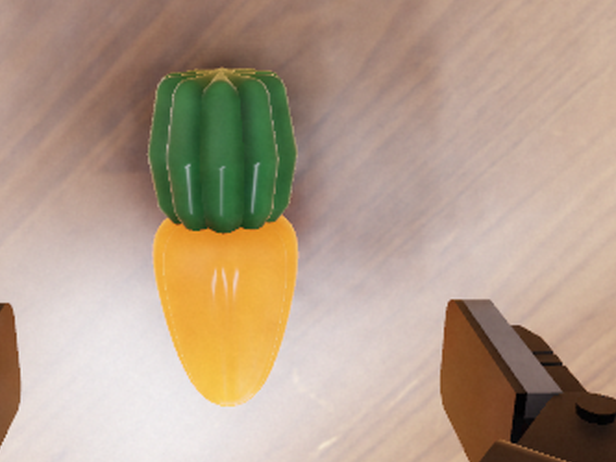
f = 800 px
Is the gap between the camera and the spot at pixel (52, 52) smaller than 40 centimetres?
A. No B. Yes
B.
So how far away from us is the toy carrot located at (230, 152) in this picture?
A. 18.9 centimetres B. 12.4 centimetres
A.
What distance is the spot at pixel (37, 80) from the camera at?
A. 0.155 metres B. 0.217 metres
B.
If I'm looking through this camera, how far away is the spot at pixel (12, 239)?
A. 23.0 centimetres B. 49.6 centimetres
A.
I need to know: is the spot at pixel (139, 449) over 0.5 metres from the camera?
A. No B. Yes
A.
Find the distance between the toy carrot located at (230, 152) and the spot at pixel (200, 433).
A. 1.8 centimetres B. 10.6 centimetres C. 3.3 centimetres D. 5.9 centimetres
B.
